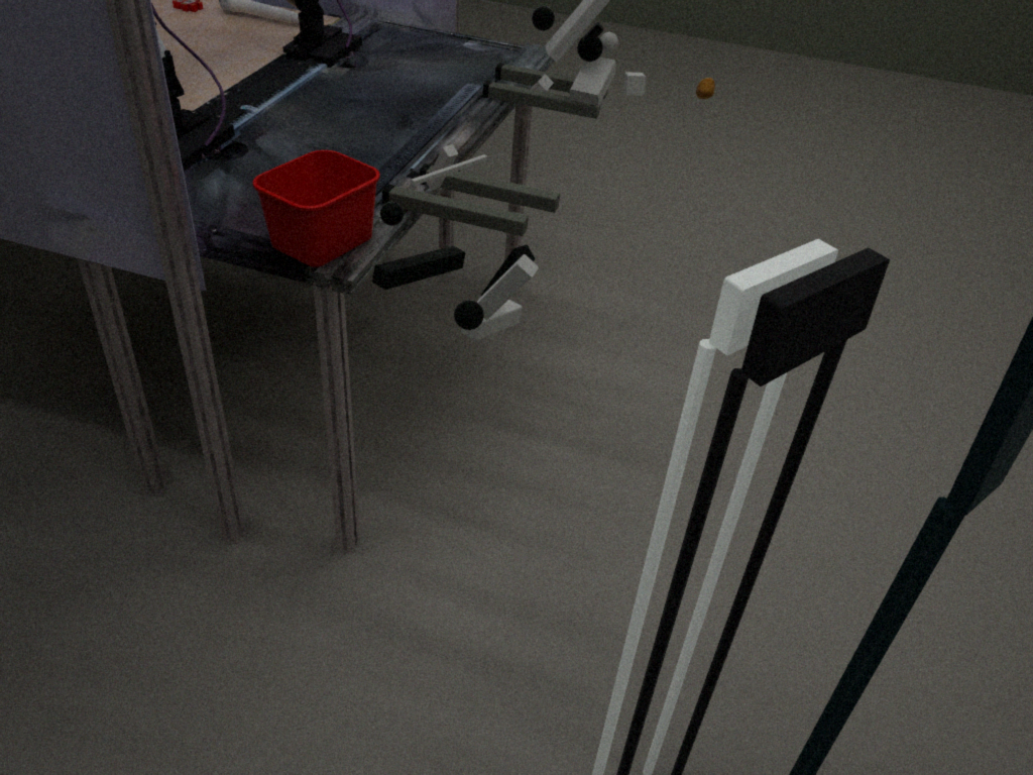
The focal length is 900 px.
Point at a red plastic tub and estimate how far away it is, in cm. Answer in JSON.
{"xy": [331, 216], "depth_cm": 148.1}
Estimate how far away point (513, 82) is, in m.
2.230
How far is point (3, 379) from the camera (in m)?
2.392
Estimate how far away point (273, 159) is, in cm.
183.3
